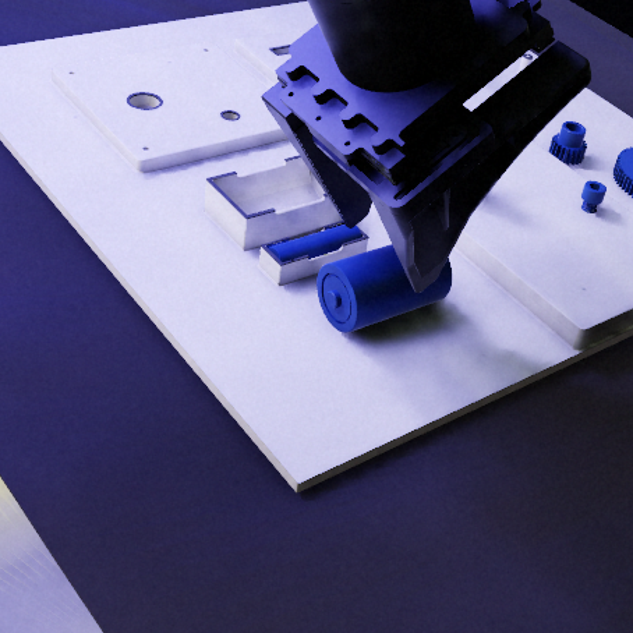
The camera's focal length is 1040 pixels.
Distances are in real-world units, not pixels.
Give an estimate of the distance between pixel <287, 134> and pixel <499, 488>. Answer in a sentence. A string stretched from pixel <287, 134> to pixel <499, 488> would measure 17.9 cm.
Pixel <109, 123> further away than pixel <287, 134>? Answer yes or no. yes
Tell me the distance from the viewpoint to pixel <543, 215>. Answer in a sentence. The z-distance from the camera to pixel <543, 215> is 56.7 cm.
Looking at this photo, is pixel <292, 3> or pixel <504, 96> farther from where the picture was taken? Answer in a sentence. Measured from the camera, the farther of pixel <292, 3> and pixel <504, 96> is pixel <292, 3>.
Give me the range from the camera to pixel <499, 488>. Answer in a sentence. By my estimate, pixel <499, 488> is 43.5 cm from the camera.
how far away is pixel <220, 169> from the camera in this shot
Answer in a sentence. The distance between the lens and pixel <220, 169> is 58.8 cm.
